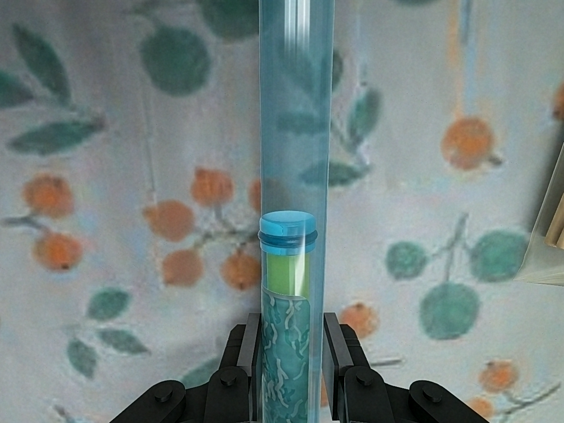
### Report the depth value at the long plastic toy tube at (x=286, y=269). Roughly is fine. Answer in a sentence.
In this image, the depth of the long plastic toy tube at (x=286, y=269) is roughly 11 cm.

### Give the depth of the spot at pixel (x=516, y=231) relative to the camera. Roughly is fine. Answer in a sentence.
The spot at pixel (x=516, y=231) lies at roughly 15 cm from the camera.

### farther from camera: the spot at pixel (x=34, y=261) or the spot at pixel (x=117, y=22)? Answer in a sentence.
Of the two, the spot at pixel (x=34, y=261) and the spot at pixel (x=117, y=22), the farther is the spot at pixel (x=34, y=261).

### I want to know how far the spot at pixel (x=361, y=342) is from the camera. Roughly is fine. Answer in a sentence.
The spot at pixel (x=361, y=342) has a depth from the camera of 16 cm.

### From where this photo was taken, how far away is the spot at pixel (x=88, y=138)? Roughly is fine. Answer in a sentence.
In camera coordinates, the spot at pixel (x=88, y=138) has a depth of 14 cm.

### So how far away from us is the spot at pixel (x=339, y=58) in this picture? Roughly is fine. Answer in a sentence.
The spot at pixel (x=339, y=58) lies at roughly 14 cm from the camera.

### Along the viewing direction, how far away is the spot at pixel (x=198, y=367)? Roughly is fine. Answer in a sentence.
In this image, the depth of the spot at pixel (x=198, y=367) is roughly 17 cm.

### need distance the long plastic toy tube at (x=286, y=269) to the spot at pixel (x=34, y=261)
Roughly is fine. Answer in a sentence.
The Euclidean distance from the long plastic toy tube at (x=286, y=269) to the spot at pixel (x=34, y=261) measures 14 cm.

